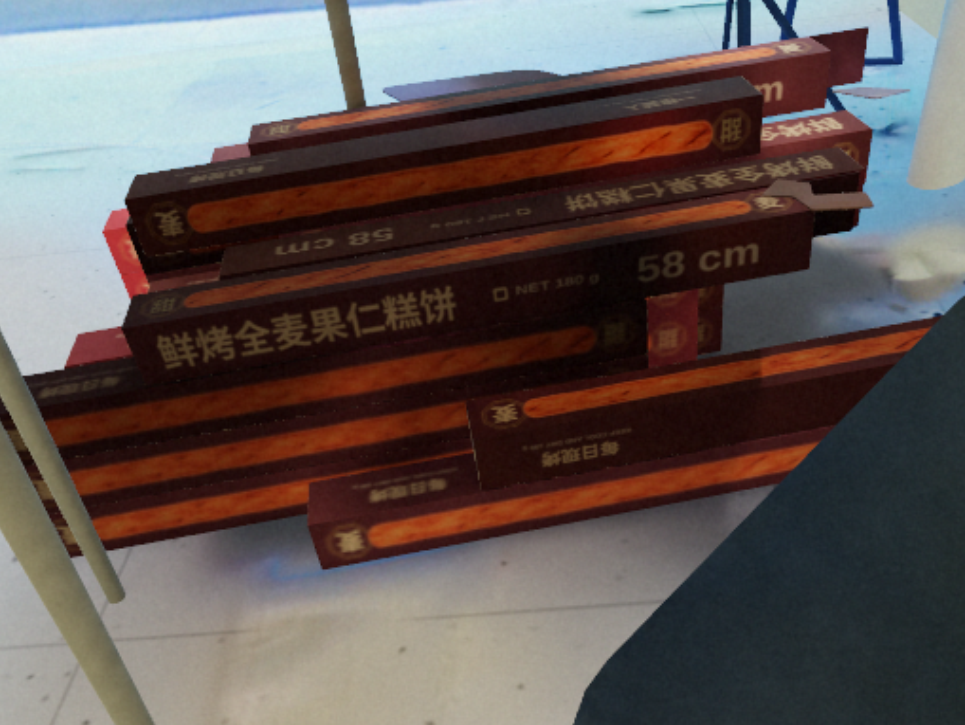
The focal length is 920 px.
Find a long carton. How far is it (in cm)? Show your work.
Pixel: (744, 410)
Endpoints: (703, 359), (718, 445)
Apparent span = √((718 - 703)² + (445 - 359)²) = 87 px
True span ≈ 8.0 cm
Distance = focal length × true span / apparent span = 920 × 8.0 / 87 = 84.6 cm
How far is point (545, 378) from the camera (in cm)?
84.8
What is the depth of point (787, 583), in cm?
44.4
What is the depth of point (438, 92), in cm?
113.7
